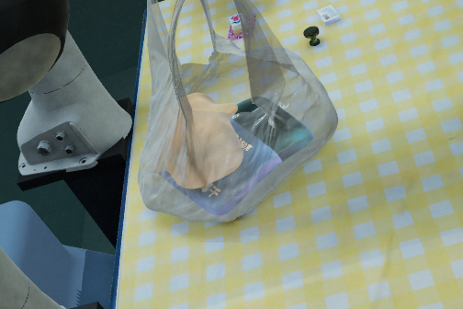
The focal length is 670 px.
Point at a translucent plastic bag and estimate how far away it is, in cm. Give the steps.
Location: (242, 154)
Endpoints: (151, 93), (331, 101)
Apparent size = √((331 − 151)² + (101 − 93)²) = 180 px
Real size ≈ 26.9 cm
Distance = focal length × real size ÷ apparent size = 670 × 26.9 ÷ 180 = 100.1 cm
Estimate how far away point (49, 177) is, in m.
1.199
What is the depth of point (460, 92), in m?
1.059
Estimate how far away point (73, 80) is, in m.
1.116
